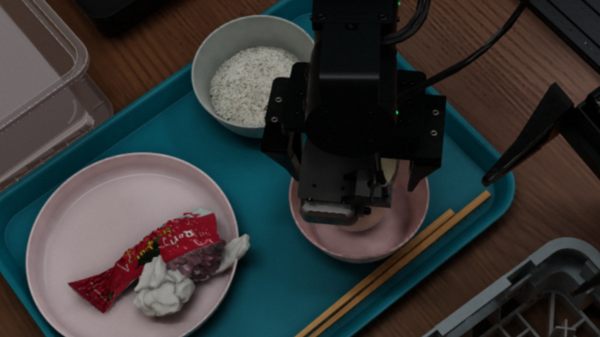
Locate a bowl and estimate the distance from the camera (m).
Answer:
[226, 44], 0.953 m

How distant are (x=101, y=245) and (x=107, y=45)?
21.3 centimetres

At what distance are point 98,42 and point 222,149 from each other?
17.7 centimetres

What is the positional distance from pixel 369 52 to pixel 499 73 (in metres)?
0.378

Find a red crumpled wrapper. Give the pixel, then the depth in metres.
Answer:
[187,231], 0.851 metres

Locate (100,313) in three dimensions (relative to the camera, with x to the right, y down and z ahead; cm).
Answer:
(-17.0, 12.4, 87.5)

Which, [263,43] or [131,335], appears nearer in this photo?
[131,335]

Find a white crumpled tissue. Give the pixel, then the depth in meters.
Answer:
(162,292), 0.841 meters

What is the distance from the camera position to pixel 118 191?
0.924 meters

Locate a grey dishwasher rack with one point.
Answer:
(549, 268)

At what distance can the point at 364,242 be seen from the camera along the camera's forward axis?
887 mm

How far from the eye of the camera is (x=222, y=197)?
2.931 ft

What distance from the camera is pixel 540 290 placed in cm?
83.3

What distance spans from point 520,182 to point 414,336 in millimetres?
172

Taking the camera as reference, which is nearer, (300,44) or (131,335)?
(131,335)

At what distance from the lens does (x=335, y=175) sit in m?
0.710

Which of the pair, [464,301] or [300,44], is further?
[300,44]

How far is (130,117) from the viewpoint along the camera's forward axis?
94.5cm

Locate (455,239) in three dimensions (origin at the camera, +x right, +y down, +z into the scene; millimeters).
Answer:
(134, 61, 881)

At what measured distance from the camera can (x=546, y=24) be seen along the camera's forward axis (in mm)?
976

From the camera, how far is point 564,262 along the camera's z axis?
809 millimetres
